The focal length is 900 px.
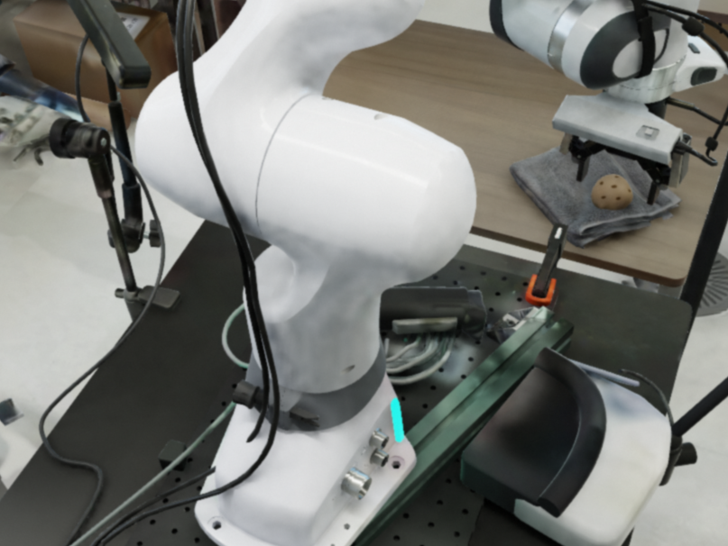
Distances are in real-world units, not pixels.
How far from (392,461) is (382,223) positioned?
0.35 m

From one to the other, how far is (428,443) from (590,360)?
8.79 inches

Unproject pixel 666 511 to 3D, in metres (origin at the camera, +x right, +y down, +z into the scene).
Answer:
(0.554, 0.441, 1.712)

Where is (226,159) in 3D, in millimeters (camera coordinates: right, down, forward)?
(-91, -76, 596)

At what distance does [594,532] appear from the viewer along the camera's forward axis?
798mm

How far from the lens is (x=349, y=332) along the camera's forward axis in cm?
69.6

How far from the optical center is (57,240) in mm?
2267

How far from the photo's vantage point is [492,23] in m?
1.03

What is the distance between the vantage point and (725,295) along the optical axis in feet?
6.76

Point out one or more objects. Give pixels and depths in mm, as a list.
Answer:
- round spotted toy (620, 195): 1194 mm

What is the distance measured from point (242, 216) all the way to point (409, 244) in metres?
0.12

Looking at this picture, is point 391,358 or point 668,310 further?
point 668,310

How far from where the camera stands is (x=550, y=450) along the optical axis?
0.85 metres

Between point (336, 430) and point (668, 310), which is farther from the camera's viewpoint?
point (668, 310)

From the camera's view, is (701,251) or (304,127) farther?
(701,251)

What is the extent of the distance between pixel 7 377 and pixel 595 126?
57.79 inches

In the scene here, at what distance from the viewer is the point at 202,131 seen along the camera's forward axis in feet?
1.82

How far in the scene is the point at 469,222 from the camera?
0.59m
